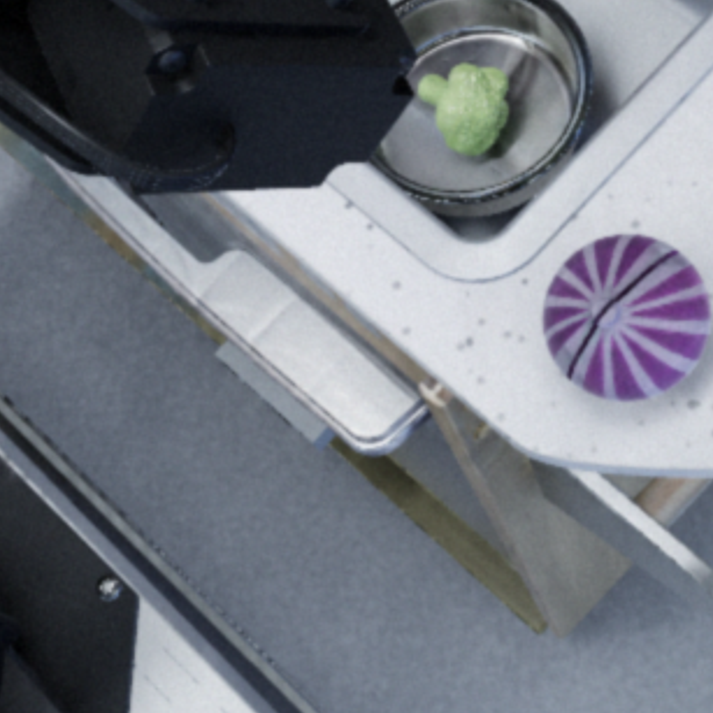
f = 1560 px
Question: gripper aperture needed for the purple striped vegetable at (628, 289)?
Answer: 5.5 cm

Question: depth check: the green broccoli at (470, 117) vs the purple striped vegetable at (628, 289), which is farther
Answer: the green broccoli

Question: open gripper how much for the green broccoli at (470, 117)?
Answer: 3.3 cm

